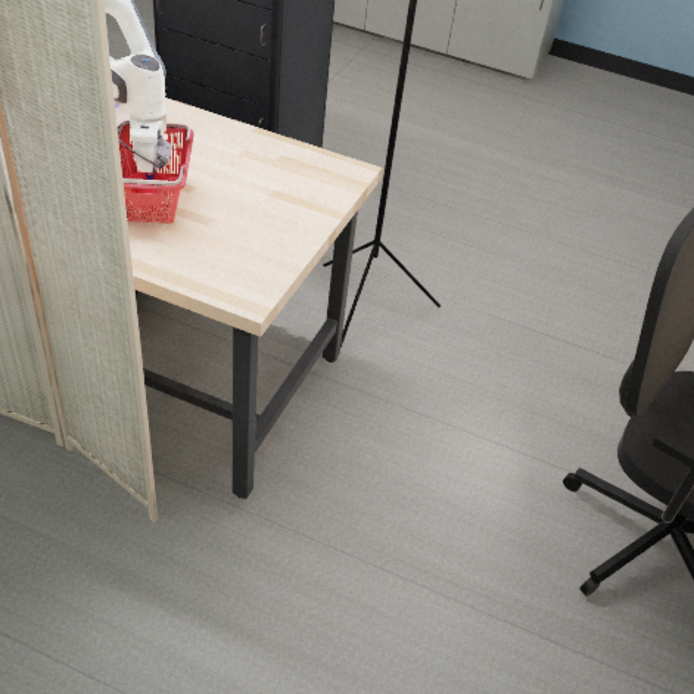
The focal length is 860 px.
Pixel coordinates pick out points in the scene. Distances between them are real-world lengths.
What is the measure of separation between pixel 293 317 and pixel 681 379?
1378mm

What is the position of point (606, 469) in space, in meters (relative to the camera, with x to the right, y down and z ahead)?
(0.847, 0.399, 2.777)

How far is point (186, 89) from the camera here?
2881mm

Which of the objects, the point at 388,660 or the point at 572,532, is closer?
the point at 388,660

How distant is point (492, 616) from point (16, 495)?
1396 mm

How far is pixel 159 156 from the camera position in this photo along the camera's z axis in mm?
2143

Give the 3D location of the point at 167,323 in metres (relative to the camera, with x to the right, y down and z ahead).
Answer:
(-0.638, -0.084, 3.066)

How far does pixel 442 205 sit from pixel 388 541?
1.75 meters

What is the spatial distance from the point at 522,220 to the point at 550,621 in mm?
1905

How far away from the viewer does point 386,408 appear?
9.433 feet

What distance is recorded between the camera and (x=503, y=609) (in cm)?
238.7

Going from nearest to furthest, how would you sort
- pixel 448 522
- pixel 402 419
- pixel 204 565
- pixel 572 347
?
pixel 204 565, pixel 448 522, pixel 402 419, pixel 572 347

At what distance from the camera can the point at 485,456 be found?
2.77 metres

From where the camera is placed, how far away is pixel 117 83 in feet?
6.77

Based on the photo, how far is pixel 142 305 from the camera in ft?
10.23

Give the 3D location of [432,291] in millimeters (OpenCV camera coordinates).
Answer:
(334, -219, 3333)

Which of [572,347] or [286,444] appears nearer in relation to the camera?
[286,444]

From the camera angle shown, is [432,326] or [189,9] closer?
[189,9]

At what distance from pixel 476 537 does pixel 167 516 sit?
2.982 feet

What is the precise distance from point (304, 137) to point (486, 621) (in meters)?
1.79

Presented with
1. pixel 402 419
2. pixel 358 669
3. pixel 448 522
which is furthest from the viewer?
pixel 402 419

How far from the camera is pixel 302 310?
3.18m

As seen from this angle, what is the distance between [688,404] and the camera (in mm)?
2348
